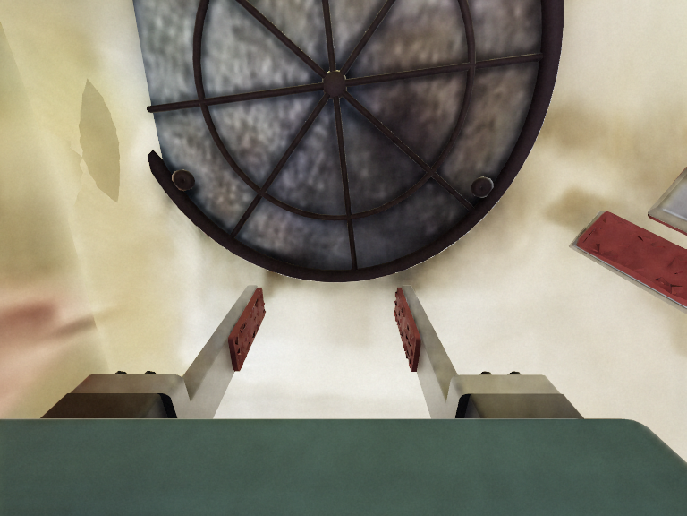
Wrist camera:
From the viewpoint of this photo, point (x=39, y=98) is 84mm away.
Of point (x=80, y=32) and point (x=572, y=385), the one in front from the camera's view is point (x=80, y=32).
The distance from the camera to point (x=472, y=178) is 125mm.
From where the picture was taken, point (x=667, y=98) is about 121mm away.
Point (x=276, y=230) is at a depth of 134mm.
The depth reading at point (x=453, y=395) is 74mm.
